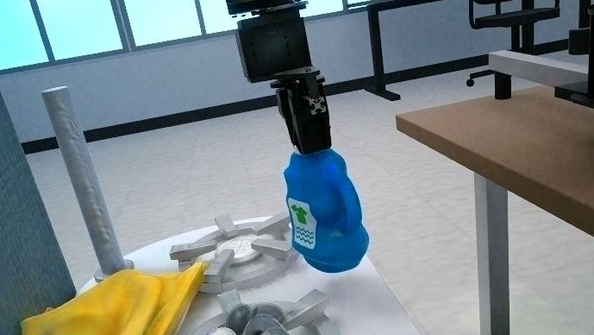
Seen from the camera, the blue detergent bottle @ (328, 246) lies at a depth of 35.7 cm.
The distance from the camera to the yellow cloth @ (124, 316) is 35.3 cm.
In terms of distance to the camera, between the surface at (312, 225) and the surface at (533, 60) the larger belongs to the surface at (533, 60).
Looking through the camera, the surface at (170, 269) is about 48.8 cm away.
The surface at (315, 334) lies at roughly 35.2 cm from the camera.
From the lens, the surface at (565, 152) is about 36.1 cm away.
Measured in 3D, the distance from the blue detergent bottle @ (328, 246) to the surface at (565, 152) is 19.9 cm.
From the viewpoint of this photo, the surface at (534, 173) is 33.3 cm away.
